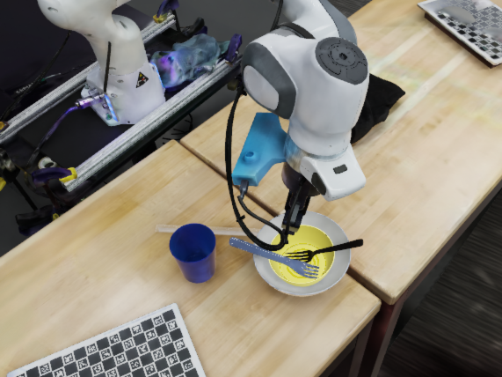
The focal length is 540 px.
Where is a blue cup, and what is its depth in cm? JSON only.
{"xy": [199, 241], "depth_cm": 101.8}
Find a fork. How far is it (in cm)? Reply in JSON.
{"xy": [269, 255], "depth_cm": 96.7}
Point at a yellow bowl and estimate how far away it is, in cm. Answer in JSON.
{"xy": [323, 261], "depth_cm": 100.1}
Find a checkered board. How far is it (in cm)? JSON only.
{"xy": [470, 14], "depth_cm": 145.9}
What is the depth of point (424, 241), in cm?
106.1
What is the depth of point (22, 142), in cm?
131.8
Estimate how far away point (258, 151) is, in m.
0.77
